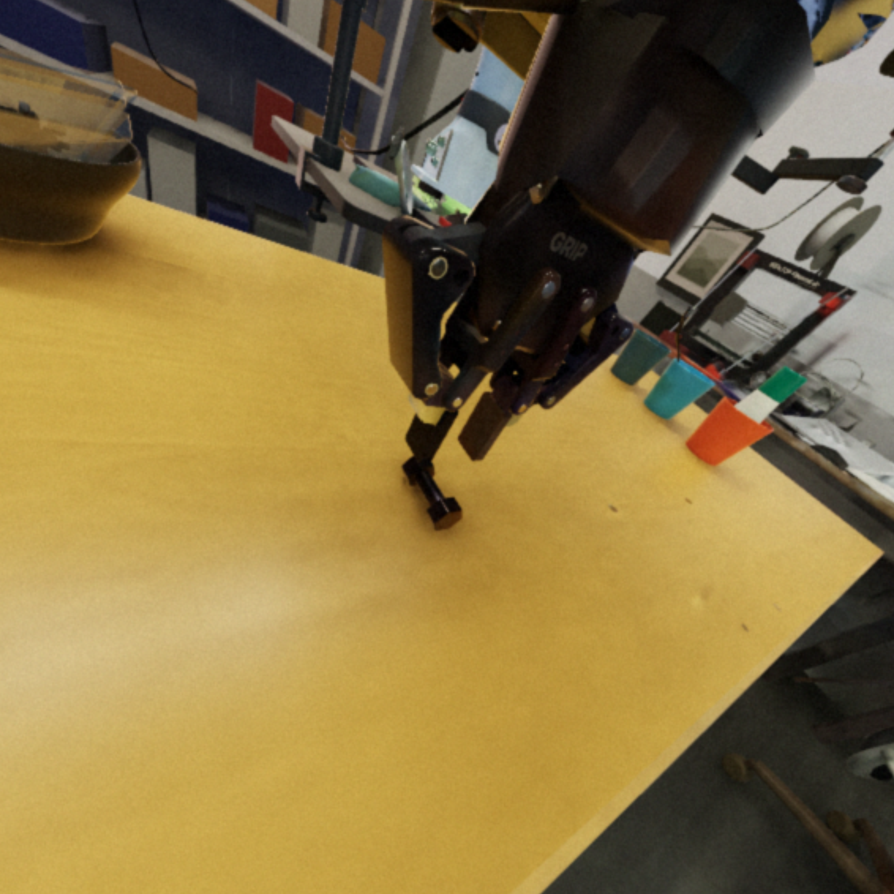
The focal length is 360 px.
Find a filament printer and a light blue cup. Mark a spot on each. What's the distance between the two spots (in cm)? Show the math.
Filament printer: at (719, 307), depth ≈ 152.9 cm
Light blue cup: at (673, 384), depth ≈ 59.7 cm
Offset in the image plane ≈ 100.4 cm
Depth offset = 152.9 − 59.7 = 93.2 cm
Straight-line distance = √(offset in the image plane² + depth offset²) = √(100.4² + 93.2²) = 137.0 cm
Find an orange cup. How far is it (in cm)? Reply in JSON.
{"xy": [719, 443], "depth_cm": 53.0}
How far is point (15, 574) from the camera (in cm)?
12.4
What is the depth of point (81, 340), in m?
0.21
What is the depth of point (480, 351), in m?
0.15
